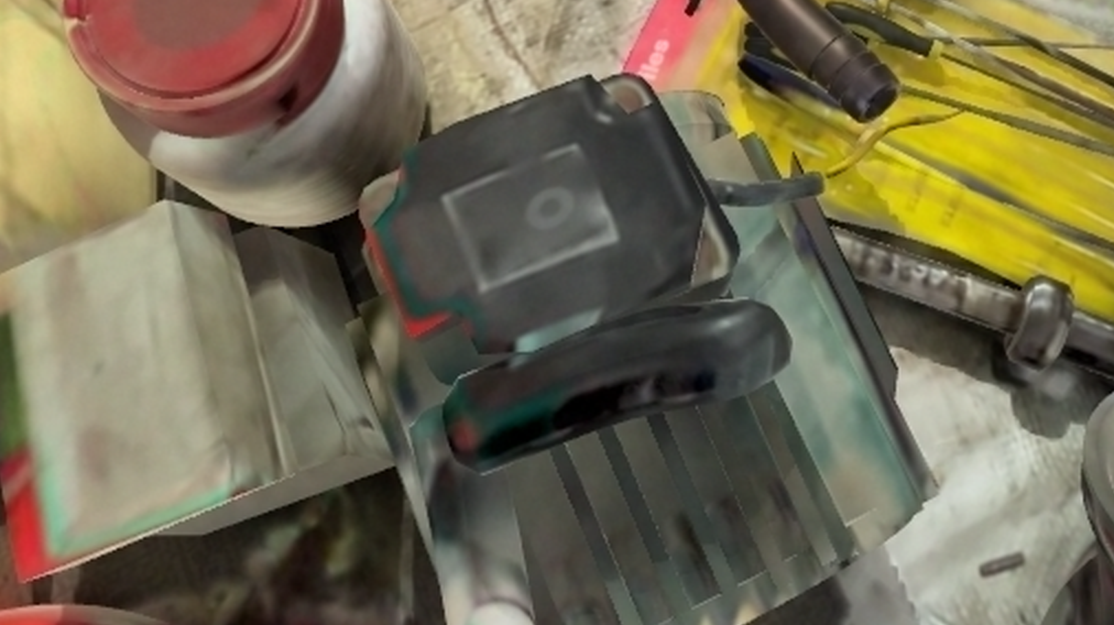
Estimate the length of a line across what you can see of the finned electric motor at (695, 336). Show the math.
Actual span ~ 13.1 cm
Edges: (614, 75), (780, 604)
Span in the image = sqrt((780 - 614)**2 + (604 - 75)**2) = 554 px
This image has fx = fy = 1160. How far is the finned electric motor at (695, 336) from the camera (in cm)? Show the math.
Distance = focal length * actual span / span in the image = 1160 * 13.1 / 554 = 27.4 cm
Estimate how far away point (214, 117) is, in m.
0.326
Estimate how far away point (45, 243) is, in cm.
36.4
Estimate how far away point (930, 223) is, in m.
0.412
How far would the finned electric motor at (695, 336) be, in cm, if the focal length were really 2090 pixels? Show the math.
Distance = focal length * actual span / span in the image = 2090 * 13.1 / 554 = 49.4 cm
